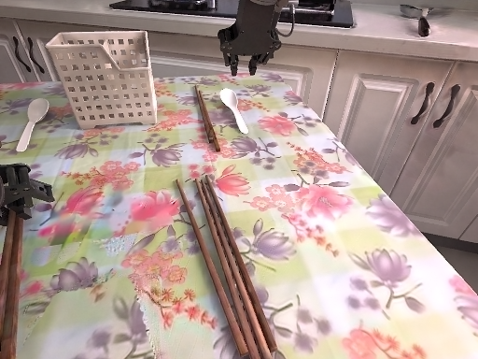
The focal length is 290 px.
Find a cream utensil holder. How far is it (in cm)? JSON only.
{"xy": [80, 83], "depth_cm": 49.5}
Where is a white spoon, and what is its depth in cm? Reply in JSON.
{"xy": [35, 109], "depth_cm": 58.5}
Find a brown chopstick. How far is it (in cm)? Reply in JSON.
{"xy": [10, 310], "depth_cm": 23.3}
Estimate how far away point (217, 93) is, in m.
0.702
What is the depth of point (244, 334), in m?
0.267
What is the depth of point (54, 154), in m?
0.486
